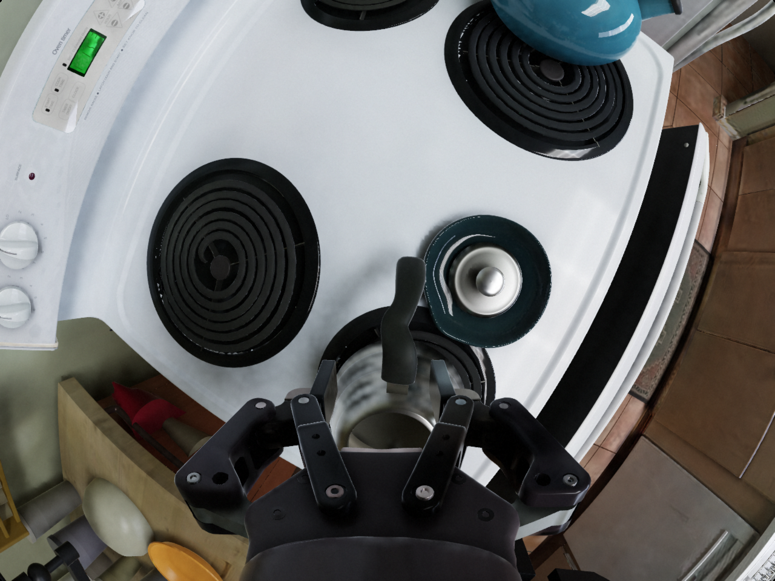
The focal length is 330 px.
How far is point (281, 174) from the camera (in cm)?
33.5
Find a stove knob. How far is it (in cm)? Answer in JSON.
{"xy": [14, 239], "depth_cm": 17.3}
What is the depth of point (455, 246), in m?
0.324
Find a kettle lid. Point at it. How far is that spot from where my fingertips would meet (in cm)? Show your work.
Where the fingertips would meet: at (383, 373), depth ≈ 18.5 cm
Kettle lid: at (485, 278), depth ≈ 29.5 cm
Ahead = object depth − fingertip depth = 29.5 − 18.5 = 11.0 cm
Right of the fingertips ≈ 9.1 cm
Down from the fingertips ≈ -5.8 cm
Distance = √(ahead² + right² + down²) = √(11.0² + 9.1² + (-5.8)²) = 15.4 cm
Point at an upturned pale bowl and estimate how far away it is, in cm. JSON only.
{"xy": [117, 514], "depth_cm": 36.6}
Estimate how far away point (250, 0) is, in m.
0.314
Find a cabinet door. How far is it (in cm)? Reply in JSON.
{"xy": [718, 391], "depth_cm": 77.0}
